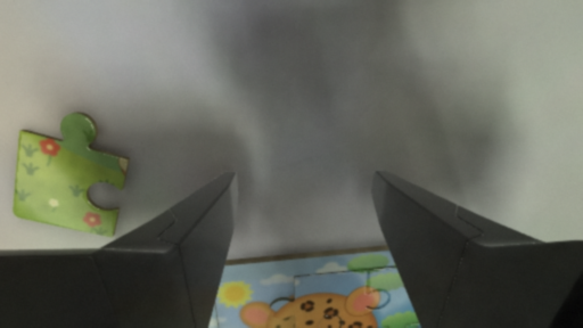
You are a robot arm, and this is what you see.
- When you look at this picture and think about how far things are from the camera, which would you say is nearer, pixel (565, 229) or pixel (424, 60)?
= pixel (424, 60)
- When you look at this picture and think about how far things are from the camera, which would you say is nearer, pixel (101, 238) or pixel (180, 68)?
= pixel (180, 68)
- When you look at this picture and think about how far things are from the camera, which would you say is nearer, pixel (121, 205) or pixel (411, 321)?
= pixel (121, 205)
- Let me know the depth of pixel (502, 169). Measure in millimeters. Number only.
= 155
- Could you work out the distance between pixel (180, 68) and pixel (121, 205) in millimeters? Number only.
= 68
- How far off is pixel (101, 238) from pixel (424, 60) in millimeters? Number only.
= 168
